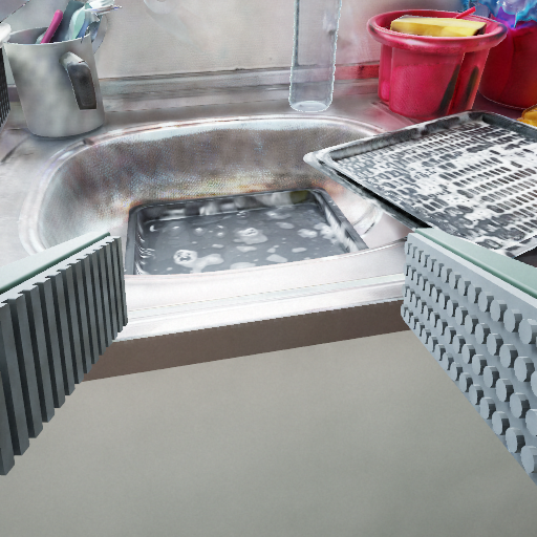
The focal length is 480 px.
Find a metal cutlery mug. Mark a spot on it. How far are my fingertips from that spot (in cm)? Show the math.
Where the fingertips would meet: at (263, 272), depth ≈ 12.2 cm
Metal cutlery mug: at (66, 81), depth ≈ 57.7 cm
Forward = object depth - fingertip depth = 57.7 - 12.2 = 45.5 cm
Right of the fingertips ≈ -24.2 cm
Down from the fingertips ≈ -22.7 cm
Straight-line distance = sqrt(forward^2 + right^2 + down^2) = sqrt(45.5^2 + (-24.2)^2 + (-22.7)^2) = 56.3 cm
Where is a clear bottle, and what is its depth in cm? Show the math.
Location: (320, 48)
Edges: (292, 54), (335, 56)
Size in pixels = sqrt((335 - 292)^2 + (56 - 54)^2) = 43 px
True size ≈ 5.9 cm
Depth = focal length * true size / size in pixels = 480 * 5.9 / 43 = 65.9 cm
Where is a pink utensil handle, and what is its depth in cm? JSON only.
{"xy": [52, 25], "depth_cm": 60.6}
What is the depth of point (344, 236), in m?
0.588
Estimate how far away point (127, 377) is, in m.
0.402
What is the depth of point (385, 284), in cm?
36.0
